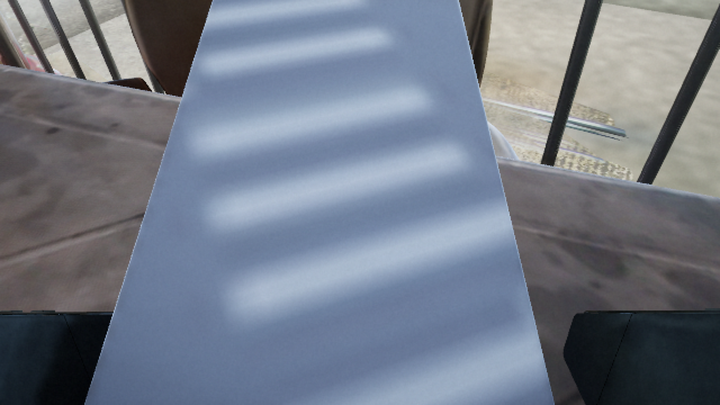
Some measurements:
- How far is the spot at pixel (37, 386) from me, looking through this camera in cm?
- 6.8 cm
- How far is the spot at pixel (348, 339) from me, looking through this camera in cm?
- 6.5 cm
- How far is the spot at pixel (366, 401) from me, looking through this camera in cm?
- 6.1 cm
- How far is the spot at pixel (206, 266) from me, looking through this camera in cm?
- 7.0 cm
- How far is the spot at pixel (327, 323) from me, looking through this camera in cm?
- 6.6 cm
